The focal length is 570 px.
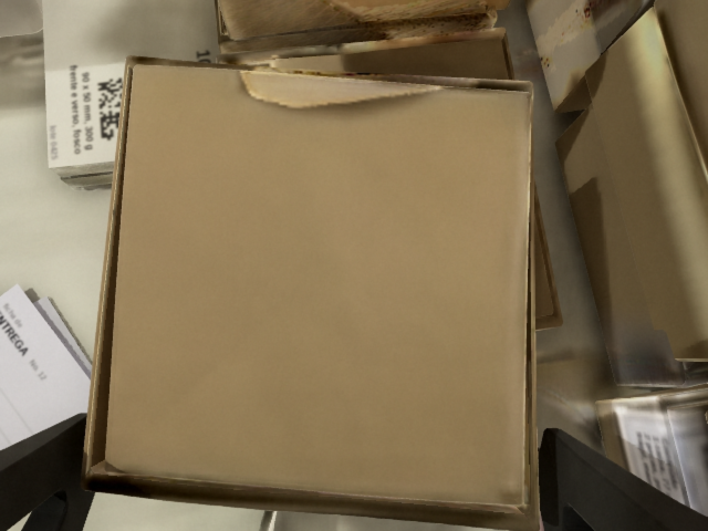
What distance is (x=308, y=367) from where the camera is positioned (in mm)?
99

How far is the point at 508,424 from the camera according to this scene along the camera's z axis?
0.321ft

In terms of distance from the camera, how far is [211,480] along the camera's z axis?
0.097 m

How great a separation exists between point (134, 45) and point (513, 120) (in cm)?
11.7

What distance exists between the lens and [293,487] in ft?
0.316

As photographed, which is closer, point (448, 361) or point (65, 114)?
point (448, 361)

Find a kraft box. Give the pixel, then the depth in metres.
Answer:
(283, 222), 0.103 metres

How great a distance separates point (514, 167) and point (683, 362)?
7.0 cm

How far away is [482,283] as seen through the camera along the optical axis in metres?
0.102

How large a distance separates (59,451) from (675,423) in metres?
0.127

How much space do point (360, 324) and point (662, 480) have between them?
0.289ft

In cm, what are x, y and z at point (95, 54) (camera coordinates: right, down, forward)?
(-7.5, -6.1, 16.5)

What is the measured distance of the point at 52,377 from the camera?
15.8 cm

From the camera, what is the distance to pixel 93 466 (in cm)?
9.9

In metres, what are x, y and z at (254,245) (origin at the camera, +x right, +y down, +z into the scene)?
(-0.018, -0.004, 0.103)

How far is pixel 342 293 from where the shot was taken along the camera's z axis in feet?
0.332

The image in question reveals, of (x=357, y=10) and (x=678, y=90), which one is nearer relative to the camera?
(x=678, y=90)

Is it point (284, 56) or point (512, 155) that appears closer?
point (512, 155)
